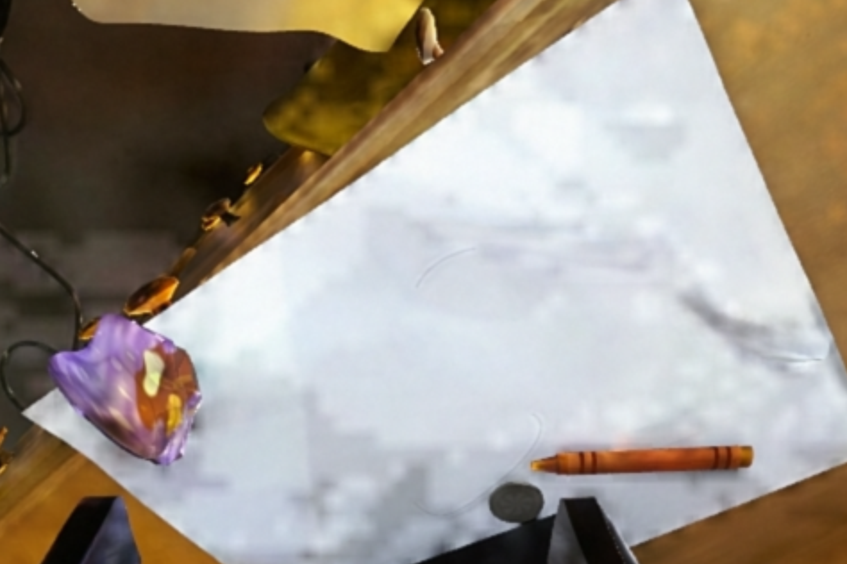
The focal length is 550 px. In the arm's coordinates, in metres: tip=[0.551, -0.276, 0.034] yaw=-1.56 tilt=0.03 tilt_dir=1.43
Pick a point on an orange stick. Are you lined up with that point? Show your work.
Orange stick: pixel (679, 463)
Going straight down, the gripper lands at: (367, 295)
Offset right in the picture: about 0.127 m
Offset up in the picture: about -0.074 m
Picture right, in the arm's axes = (cos(yaw), sin(yaw)) = (cos(-1.56), sin(-1.56)) = (0.011, -1.000)
Picture up, in the arm's axes = (-sin(yaw), cos(yaw)) = (1.000, 0.011)
Move = offset right * picture right + offset up * picture up = 0.127 * (0.011, -1.000) + (-0.074) * (1.000, 0.011) = (-0.073, -0.128) m
Goal = tip + move = (0.551, -0.276) + (-0.073, -0.128) = (0.478, -0.404) m
Distance to move = sqrt((-0.073)^2 + (-0.128)^2) = 0.147 m
Lined up (within 0.02 m)? 0.147 >= 0.02, so no
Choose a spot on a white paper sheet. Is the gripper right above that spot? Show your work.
White paper sheet: pixel (394, 413)
Going straight down, the gripper lands at: (367, 295)
Offset right in the picture: about 0.010 m
Offset up in the picture: about -0.055 m
Picture right, in the arm's axes = (cos(yaw), sin(yaw)) = (cos(-1.56), sin(-1.56)) = (0.011, -1.000)
Picture up, in the arm's axes = (-sin(yaw), cos(yaw)) = (1.000, 0.011)
Move = offset right * picture right + offset up * picture up = 0.010 * (0.011, -1.000) + (-0.055) * (1.000, 0.011) = (-0.055, -0.011) m
Goal = tip + move = (0.551, -0.276) + (-0.055, -0.011) = (0.496, -0.287) m
Distance to move = sqrt((-0.055)^2 + (-0.011)^2) = 0.056 m
Lined up (within 0.02 m)? 0.056 >= 0.02, so no
